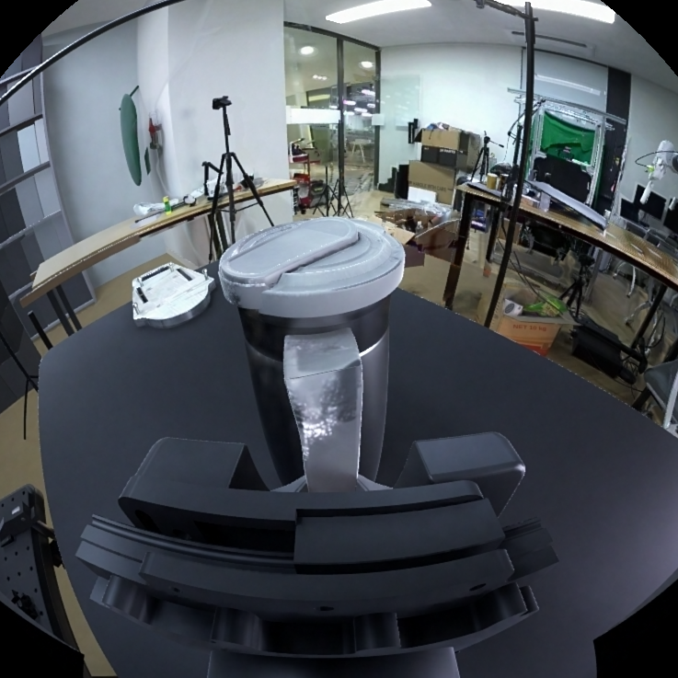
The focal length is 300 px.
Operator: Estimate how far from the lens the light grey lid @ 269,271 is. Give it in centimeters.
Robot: 10.2 centimeters
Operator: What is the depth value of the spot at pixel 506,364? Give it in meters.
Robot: 0.397 meters
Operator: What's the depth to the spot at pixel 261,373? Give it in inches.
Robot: 5.6 inches
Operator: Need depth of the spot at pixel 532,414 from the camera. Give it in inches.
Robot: 12.7 inches
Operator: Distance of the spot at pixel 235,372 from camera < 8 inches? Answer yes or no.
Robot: no
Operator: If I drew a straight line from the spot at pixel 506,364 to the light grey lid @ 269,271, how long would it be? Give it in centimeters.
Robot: 41.0 centimeters
